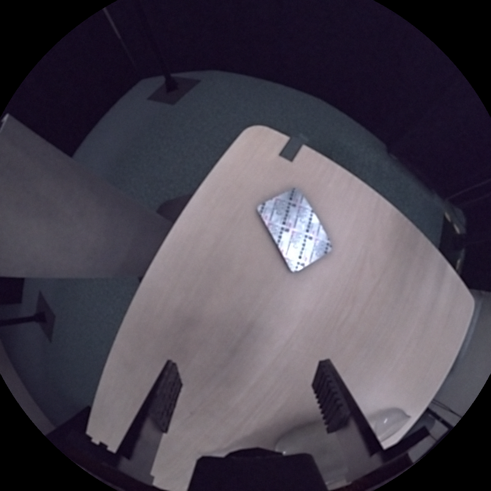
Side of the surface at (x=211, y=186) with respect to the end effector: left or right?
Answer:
Left.
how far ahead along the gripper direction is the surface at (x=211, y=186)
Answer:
That'd be 16.2 centimetres.
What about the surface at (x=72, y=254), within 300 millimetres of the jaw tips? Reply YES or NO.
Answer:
YES
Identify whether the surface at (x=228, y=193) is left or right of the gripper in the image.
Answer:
Left, judging by the image.
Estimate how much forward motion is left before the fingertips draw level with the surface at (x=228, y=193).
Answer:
The surface at (x=228, y=193): 15.8 centimetres.
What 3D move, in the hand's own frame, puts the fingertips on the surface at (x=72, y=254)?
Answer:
It's 21.8 centimetres to the left, 4.9 centimetres up and 8.8 centimetres forward.
